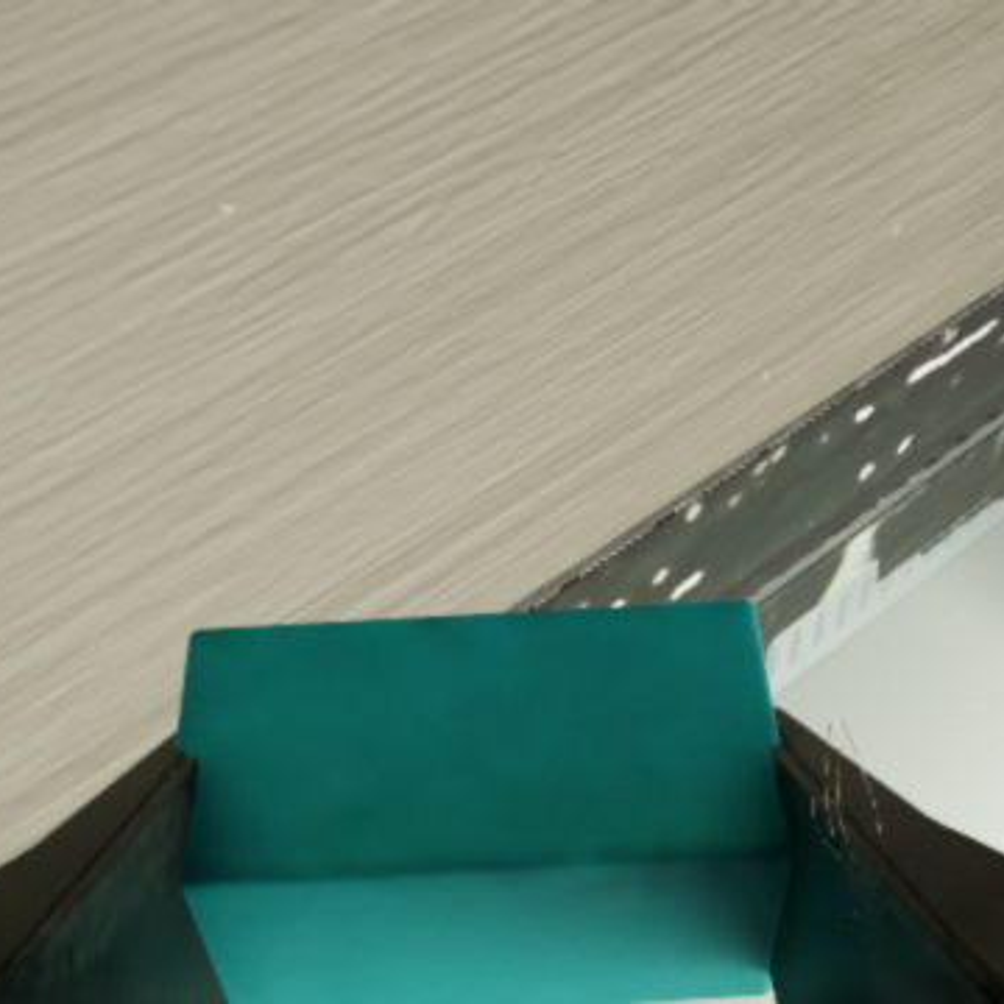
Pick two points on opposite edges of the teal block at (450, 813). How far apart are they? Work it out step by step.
Physical size ≈ 4.7 cm
Edges: (189, 828), (780, 796)
Apparent size = √((780 − 189)² + (828 − 796)²) = 592 px
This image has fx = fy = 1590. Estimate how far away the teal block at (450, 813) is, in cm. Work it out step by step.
Distance from the camera = focal length × physical size / apparent size = 1590 × 4.7 / 592 = 12.6 cm
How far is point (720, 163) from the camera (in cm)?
33.0
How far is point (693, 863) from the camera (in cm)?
12.5
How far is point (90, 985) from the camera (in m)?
0.10
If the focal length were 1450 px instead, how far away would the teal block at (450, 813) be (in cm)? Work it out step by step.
Distance from the camera = focal length × physical size / apparent size = 1450 × 4.7 / 592 = 11.5 cm
